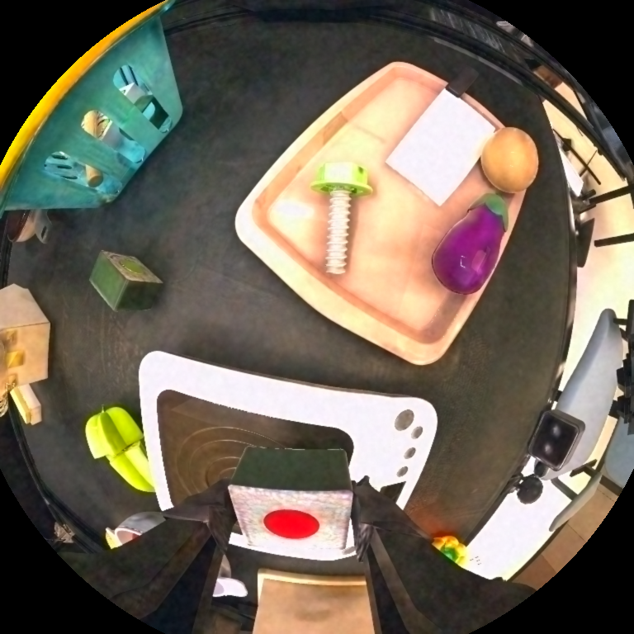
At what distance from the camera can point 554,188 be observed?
0.425ft

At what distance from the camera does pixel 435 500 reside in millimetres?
150

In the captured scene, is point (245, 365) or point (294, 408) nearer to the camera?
point (294, 408)

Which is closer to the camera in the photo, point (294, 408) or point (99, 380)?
point (294, 408)

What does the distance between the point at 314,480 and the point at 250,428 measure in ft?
0.202

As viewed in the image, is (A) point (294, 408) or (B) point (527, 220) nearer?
(A) point (294, 408)

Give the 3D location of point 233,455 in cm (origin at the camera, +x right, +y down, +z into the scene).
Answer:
(-4.6, 7.7, 11.4)

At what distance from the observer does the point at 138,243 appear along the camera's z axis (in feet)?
0.462

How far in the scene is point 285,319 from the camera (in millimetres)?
142

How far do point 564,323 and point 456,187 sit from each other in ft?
0.526

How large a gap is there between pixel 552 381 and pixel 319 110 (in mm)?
301

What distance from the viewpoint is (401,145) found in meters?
0.125

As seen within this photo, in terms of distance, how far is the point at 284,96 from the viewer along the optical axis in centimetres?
13.2

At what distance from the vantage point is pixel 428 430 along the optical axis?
12.2cm

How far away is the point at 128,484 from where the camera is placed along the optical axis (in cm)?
15.7

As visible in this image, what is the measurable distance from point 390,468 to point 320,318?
100 mm

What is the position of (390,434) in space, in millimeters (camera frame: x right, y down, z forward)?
(38, 62, 113)
